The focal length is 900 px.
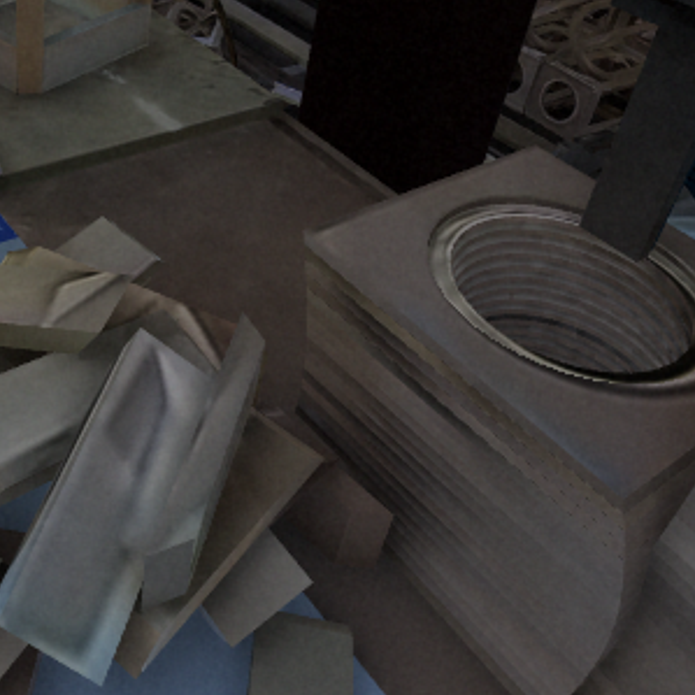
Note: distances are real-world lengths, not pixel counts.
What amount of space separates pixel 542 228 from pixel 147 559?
0.19 meters

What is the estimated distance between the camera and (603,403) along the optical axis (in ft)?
0.89

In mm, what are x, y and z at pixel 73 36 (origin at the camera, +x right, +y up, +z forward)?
(-161, 184, 500)

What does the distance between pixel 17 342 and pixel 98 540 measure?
0.07 meters

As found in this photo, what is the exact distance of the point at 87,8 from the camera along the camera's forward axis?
1.912ft

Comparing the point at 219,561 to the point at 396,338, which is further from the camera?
the point at 396,338

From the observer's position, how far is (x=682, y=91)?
0.905ft

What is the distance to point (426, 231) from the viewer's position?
12.48 inches

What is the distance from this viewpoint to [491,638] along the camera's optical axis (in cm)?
31.4

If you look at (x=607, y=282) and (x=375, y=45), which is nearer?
(x=607, y=282)

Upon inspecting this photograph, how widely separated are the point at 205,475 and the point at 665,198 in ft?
0.54

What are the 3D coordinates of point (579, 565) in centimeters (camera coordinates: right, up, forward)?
(6.1, -5.8, 27.5)

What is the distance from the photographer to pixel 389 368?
29.9 centimetres

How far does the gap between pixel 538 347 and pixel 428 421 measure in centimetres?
9.8

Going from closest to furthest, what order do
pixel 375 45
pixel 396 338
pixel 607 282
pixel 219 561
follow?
pixel 219 561
pixel 396 338
pixel 607 282
pixel 375 45

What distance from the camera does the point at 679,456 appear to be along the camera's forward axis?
26.3cm

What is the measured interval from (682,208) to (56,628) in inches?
19.20

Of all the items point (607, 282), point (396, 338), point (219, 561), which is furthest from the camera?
point (607, 282)

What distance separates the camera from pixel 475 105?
80.2 centimetres

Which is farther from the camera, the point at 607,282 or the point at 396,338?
the point at 607,282

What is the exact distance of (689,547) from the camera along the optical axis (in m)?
0.26

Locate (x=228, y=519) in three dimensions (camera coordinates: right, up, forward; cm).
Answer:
(-3.6, -4.9, 27.3)

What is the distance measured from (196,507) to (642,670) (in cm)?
13.6
